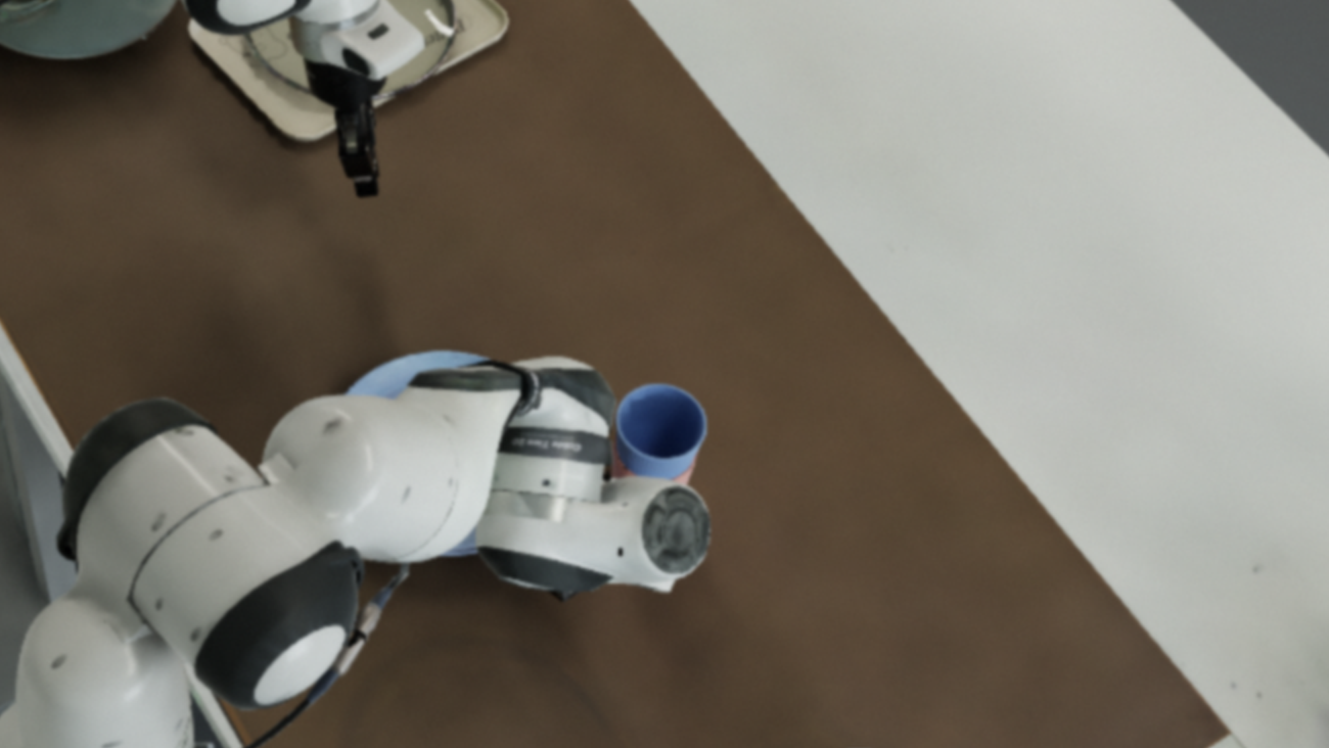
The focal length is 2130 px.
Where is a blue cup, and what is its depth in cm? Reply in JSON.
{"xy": [652, 410], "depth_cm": 199.2}
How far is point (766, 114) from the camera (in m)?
2.39
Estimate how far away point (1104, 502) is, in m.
2.14
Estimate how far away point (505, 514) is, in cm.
166.4
